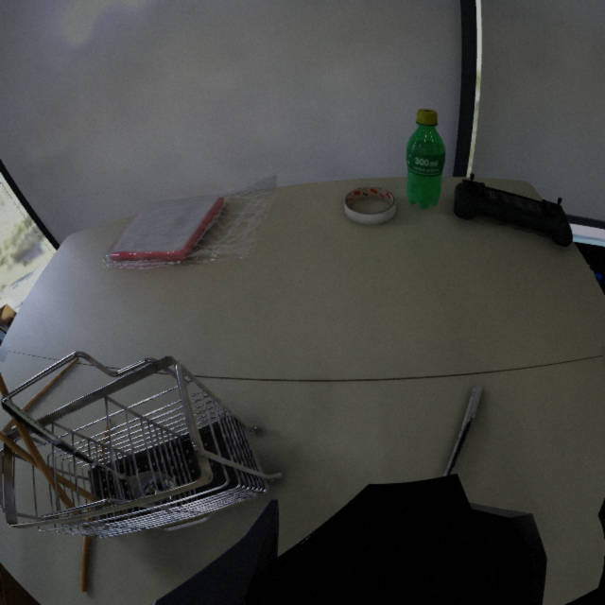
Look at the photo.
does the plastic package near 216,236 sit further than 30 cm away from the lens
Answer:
yes
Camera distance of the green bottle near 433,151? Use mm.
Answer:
About 357 mm from the camera.
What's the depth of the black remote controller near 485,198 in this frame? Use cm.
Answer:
The camera is 39.4 cm from the black remote controller near 485,198.
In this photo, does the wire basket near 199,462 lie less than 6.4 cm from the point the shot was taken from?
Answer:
no
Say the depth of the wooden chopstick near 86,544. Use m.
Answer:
Depth: 0.198 m.
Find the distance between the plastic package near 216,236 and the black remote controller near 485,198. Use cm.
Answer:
About 44.4 cm.
